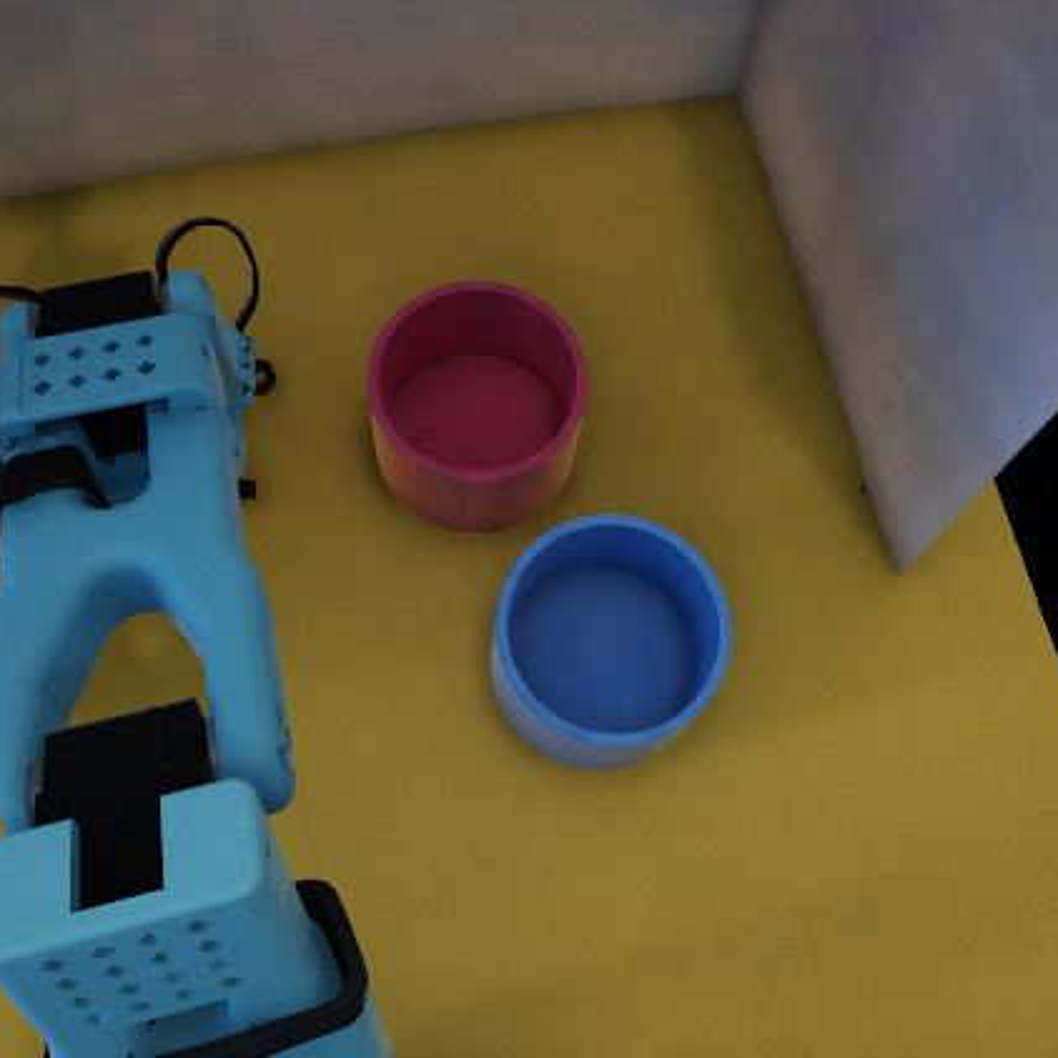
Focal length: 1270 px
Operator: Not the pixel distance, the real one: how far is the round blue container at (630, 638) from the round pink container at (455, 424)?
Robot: The distance is about 11.0 centimeters.
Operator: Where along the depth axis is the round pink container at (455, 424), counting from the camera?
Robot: Somewhere near 51.1 centimeters.
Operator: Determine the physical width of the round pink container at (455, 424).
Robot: Around 7.8 centimeters, I'd say.
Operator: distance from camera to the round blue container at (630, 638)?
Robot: About 48.4 centimeters.
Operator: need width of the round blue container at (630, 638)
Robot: roughly 9.1 centimeters
